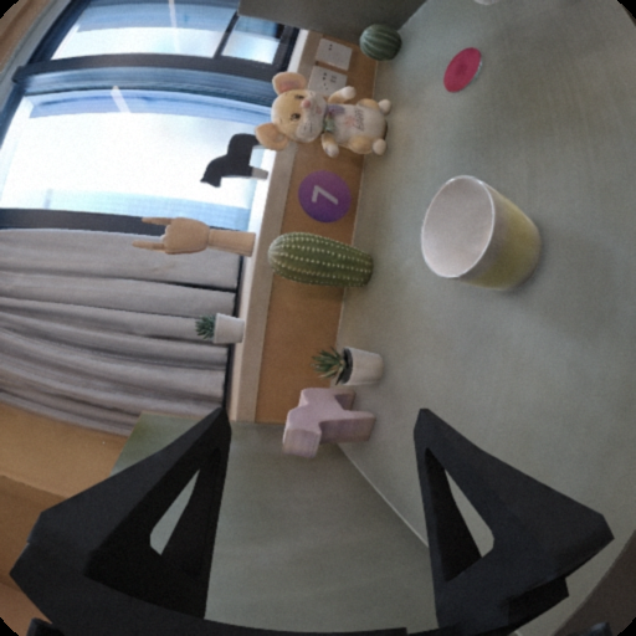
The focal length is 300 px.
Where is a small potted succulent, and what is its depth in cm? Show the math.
Pixel: (226, 327)
Opposite edges: (217, 342), (221, 314)
Span in the image = sqrt((221 - 217)**2 + (342 - 314)**2) = 28 px
Physical span ~ 5.7 cm
Distance from the camera = focal length * physical span / span in the image = 300 * 5.7 / 28 = 61.1 cm
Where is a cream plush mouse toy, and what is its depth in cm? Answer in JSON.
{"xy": [312, 116], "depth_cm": 48.3}
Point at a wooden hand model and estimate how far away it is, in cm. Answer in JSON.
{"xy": [179, 231], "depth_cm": 60.9}
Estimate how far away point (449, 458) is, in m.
0.074
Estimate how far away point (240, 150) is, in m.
0.596
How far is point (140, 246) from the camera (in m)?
0.588
